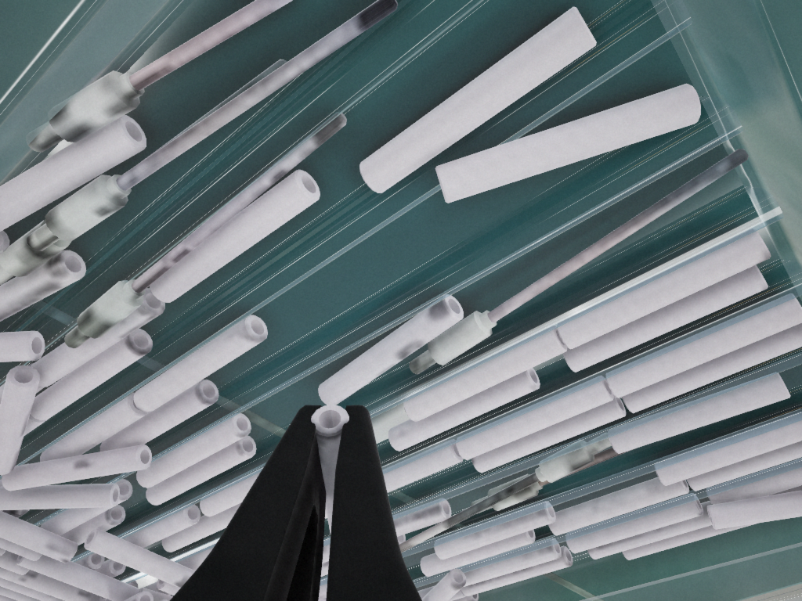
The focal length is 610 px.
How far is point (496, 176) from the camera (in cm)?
9.0
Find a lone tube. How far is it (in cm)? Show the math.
Location: (467, 174)
Endpoints: (440, 185), (699, 100)
Size in the image = √((699 - 440)² + (185 - 100)²) = 273 px
Real size ≈ 3.8 cm
Distance = focal length × real size / size in the image = 610 × 3.8 / 273 = 8.5 cm
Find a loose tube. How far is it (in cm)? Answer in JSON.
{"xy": [444, 592], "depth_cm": 19.0}
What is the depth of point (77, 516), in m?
0.171
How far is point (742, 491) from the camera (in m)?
0.156
